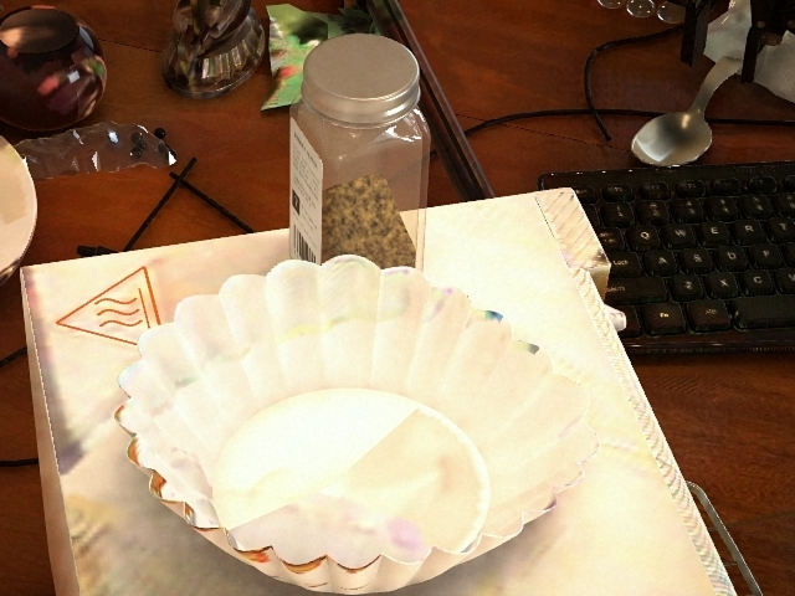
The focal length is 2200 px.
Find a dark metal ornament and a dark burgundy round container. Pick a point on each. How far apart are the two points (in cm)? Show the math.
Dark metal ornament: at (214, 61), depth ≈ 127.3 cm
Dark burgundy round container: at (67, 82), depth ≈ 121.9 cm
Offset in the image plane ≈ 7.9 cm
Depth offset = 127.3 − 121.9 = 5.4 cm
Total distance = √(offset in the image plane² + depth offset²) = √(7.9² + 5.4²) = 9.6 cm
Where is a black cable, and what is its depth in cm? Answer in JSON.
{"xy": [544, 112], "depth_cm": 127.8}
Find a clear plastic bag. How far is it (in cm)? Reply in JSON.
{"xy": [95, 140], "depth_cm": 122.4}
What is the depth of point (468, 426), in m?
0.807
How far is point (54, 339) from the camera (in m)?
0.837
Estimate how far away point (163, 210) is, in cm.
120.6
